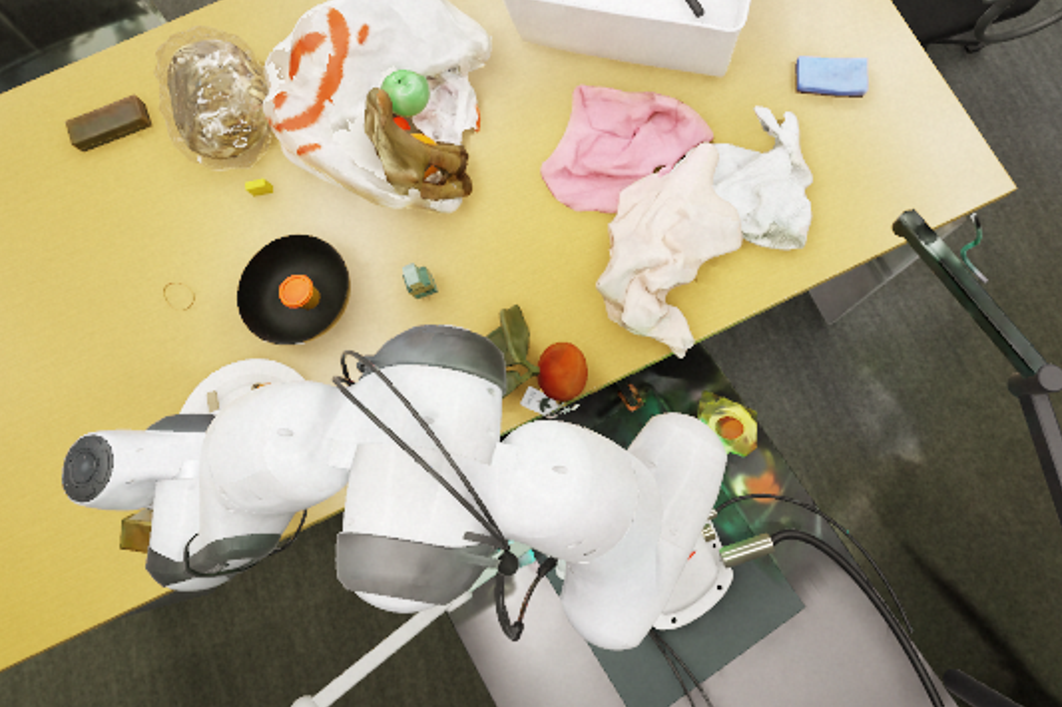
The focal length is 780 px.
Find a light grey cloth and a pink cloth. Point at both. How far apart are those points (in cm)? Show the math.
Light grey cloth: pixel (760, 184), depth: about 119.1 cm
Pink cloth: pixel (584, 180), depth: about 125.8 cm
Difference across the image: about 26.6 cm
Depth difference = 125.8 - 119.1 = 6.7 cm
Distance = sqrt(difference across the image^2 + depth difference^2) = sqrt(26.6^2 + 6.7^2) = 27.4 cm
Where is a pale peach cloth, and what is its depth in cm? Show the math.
Location: (700, 226)
Edges: (627, 330), (715, 147)
Span in pixels = sqrt((715 - 627)^2 + (330 - 147)^2) = 203 px
Physical span: about 31.8 cm
Distance = focal length * physical span / span in pixels = 780 * 31.8 / 203 = 122.2 cm
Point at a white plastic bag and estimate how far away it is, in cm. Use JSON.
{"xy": [333, 88], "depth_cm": 122.4}
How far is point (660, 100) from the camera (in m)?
1.230
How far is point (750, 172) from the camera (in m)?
1.210
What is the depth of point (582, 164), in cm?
126.0
